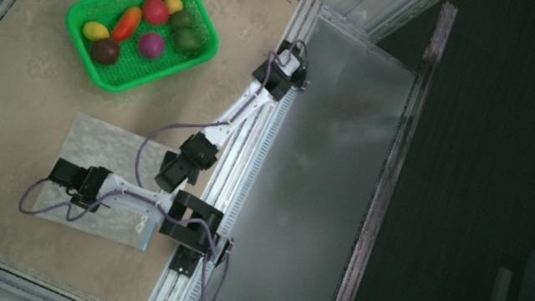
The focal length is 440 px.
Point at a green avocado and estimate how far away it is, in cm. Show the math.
Location: (180, 15)
Edges: (168, 22), (193, 16)
Apparent span = √((193 − 168)² + (22 − 16)²) = 26 px
Real span ≈ 7.8 cm
Depth = focal length × real span ÷ apparent span = 440 × 7.8 ÷ 26 = 132.0 cm
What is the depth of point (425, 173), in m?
2.572
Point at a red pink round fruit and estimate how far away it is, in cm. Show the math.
Location: (160, 15)
Edges: (142, 12), (168, 12)
Apparent span = 168 − 142 = 26 px
Real span ≈ 7.5 cm
Depth = focal length × real span ÷ apparent span = 440 × 7.5 ÷ 26 = 126.9 cm
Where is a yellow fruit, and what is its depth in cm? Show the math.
Location: (89, 29)
Edges: (83, 33), (106, 28)
Apparent span = √((106 − 83)² + (33 − 28)²) = 24 px
Real span ≈ 6.2 cm
Depth = focal length × real span ÷ apparent span = 440 × 6.2 ÷ 24 = 113.7 cm
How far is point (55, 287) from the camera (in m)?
1.137
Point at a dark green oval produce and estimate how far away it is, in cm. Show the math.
Location: (186, 41)
Edges: (172, 40), (202, 40)
Apparent span = 202 − 172 = 30 px
Real span ≈ 8.7 cm
Depth = focal length × real span ÷ apparent span = 440 × 8.7 ÷ 30 = 127.6 cm
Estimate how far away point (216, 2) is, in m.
1.422
